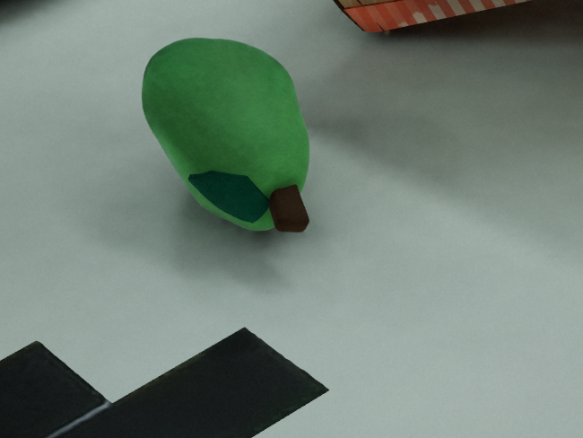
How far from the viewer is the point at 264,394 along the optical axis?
2.070ft

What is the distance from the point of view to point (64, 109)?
811mm

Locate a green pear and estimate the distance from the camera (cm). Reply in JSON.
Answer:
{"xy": [229, 89], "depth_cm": 68.9}

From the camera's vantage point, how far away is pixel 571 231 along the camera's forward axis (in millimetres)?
689

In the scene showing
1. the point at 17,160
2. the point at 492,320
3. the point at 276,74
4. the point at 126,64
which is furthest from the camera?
the point at 126,64

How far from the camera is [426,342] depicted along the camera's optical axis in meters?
0.644

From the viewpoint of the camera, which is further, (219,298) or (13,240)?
(13,240)

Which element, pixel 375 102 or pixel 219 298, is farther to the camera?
pixel 375 102

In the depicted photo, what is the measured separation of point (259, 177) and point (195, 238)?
2.09 inches

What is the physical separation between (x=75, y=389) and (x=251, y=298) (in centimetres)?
7.6

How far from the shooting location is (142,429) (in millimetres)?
623

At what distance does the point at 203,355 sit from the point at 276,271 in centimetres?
5.4

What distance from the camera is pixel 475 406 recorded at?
61.3 centimetres

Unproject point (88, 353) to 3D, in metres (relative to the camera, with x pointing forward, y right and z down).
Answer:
(0.663, -0.074, 0.049)

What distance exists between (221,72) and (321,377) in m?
0.131

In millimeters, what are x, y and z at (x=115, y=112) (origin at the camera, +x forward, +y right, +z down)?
(804, -78, -47)

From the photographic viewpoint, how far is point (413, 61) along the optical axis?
31.88 inches

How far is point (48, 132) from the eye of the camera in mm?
797
